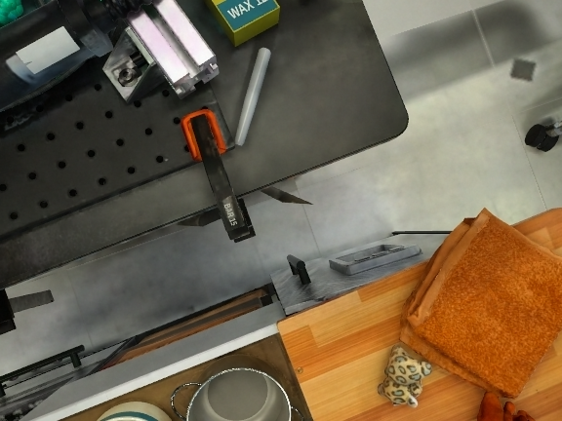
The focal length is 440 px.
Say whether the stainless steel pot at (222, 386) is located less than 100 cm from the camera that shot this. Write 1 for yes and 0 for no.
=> 1
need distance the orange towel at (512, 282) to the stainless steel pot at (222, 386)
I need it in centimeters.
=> 39.8 cm
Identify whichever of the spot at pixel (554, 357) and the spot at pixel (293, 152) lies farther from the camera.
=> The spot at pixel (554, 357)
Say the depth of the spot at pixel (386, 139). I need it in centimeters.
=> 39.7 cm
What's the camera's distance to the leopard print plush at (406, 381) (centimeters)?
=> 49.5 cm
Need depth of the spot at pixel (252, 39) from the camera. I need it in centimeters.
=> 39.4 cm
